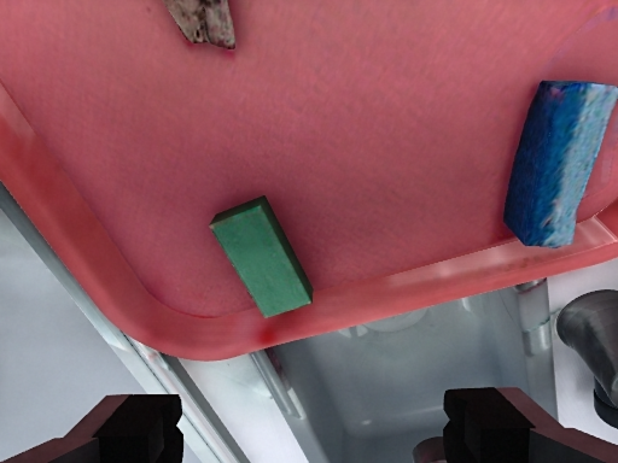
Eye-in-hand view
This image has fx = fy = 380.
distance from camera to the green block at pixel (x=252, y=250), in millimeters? Around 190 millimeters
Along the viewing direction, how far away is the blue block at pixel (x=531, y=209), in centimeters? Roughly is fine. Around 16 centimeters
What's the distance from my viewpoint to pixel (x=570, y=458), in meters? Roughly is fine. Around 0.06 meters
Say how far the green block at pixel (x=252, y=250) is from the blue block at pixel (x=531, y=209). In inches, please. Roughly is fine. Around 5 inches
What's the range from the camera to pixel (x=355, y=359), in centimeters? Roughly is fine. Around 33 centimeters
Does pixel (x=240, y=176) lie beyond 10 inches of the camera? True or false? False
